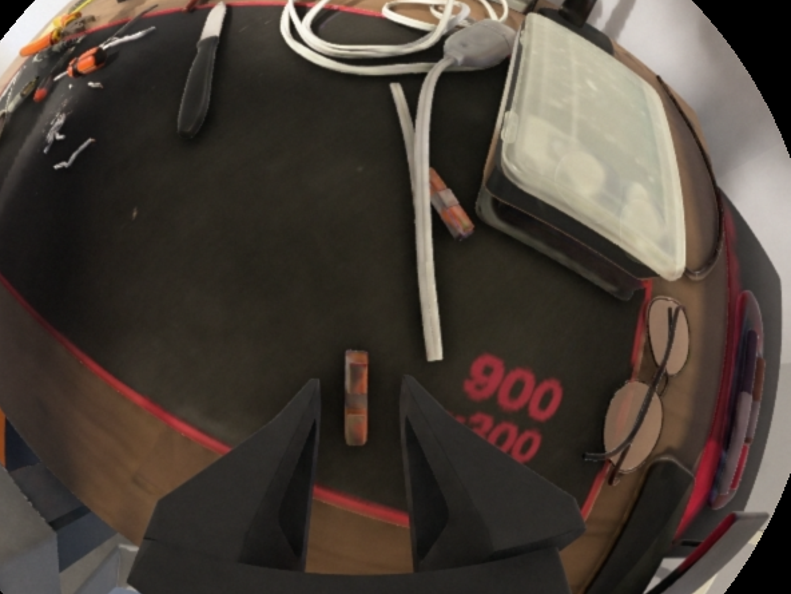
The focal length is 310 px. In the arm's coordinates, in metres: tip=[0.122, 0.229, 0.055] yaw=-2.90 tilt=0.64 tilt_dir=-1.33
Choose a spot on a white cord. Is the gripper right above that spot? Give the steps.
White cord: pixel (489, 39)
Spot straight below the gripper: (359, 388)
Gap right in the picture ≈ 0.078 m
Gap up in the picture ≈ 0.202 m
Picture right, in the arm's axes = (cos(yaw), sin(yaw)) = (cos(-2.90), sin(-2.90)) = (-0.971, -0.239)
Picture up, in the arm's axes = (-sin(yaw), cos(yaw)) = (0.239, -0.971)
Move = gap right × picture right + gap up × picture up = 0.078 × (-0.971, -0.239) + 0.202 × (0.239, -0.971) = (-0.027, -0.215) m
New position = tip + move = (0.122, 0.229) + (-0.027, -0.215) = (0.095, 0.014) m
Distance to move = √((-0.027)² + (-0.215)²) = 0.217 m
Lined up (within 0.02 m)? 0.217 ≥ 0.02, so no
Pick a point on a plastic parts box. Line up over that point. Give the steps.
Plastic parts box: pixel (599, 143)
Spot straight below the gripper: (359, 388)
Gap right in the picture ≈ 0.103 m
Gap up in the picture ≈ 0.101 m
Picture right, in the arm's axes = (cos(yaw), sin(yaw)) = (cos(-2.90), sin(-2.90)) = (-0.971, -0.239)
Picture up, in the arm's axes = (-sin(yaw), cos(yaw)) = (0.239, -0.971)
Move = gap right × picture right + gap up × picture up = 0.103 × (-0.971, -0.239) + 0.101 × (0.239, -0.971) = (-0.076, -0.123) m
New position = tip + move = (0.122, 0.229) + (-0.076, -0.123) = (0.046, 0.106) m
Distance to move = √((-0.076)² + (-0.123)²) = 0.145 m
Already lined up (within 0.02 m)? 0.145 ≥ 0.02, so no
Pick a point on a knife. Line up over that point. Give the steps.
Knife: pixel (205, 63)
Spot straight below the gripper: (359, 388)
Gap right in the picture ≈ -0.103 m
Gap up in the picture ≈ 0.190 m
Picture right, in the arm's axes = (cos(yaw), sin(yaw)) = (cos(-2.90), sin(-2.90)) = (-0.971, -0.239)
Picture up, in the arm's axes = (-sin(yaw), cos(yaw)) = (0.239, -0.971)
Move = gap right × picture right + gap up × picture up = -0.103 × (-0.971, -0.239) + 0.190 × (0.239, -0.971) = (0.145, -0.160) m
New position = tip + move = (0.122, 0.229) + (0.145, -0.160) = (0.267, 0.069) m
Distance to move = √(0.145² + (-0.160)²) = 0.216 m
Already lined up (within 0.02 m)? 0.216 ≥ 0.02, so no
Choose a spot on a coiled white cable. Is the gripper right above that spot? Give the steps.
Coiled white cable: pixel (449, 30)
Spot straight below the gripper: (359, 388)
Gap right in the picture ≈ 0.056 m
Gap up in the picture ≈ 0.219 m
Picture right, in the arm's axes = (cos(yaw), sin(yaw)) = (cos(-2.90), sin(-2.90)) = (-0.971, -0.239)
Picture up, in the arm's axes = (-sin(yaw), cos(yaw)) = (0.239, -0.971)
Move = gap right × picture right + gap up × picture up = 0.056 × (-0.971, -0.239) + 0.219 × (0.239, -0.971) = (-0.002, -0.226) m
New position = tip + move = (0.122, 0.229) + (-0.002, -0.226) = (0.120, 0.003) m
Distance to move = √((-0.002)² + (-0.226)²) = 0.226 m
Lined up (within 0.02 m)? 0.226 ≥ 0.02, so no
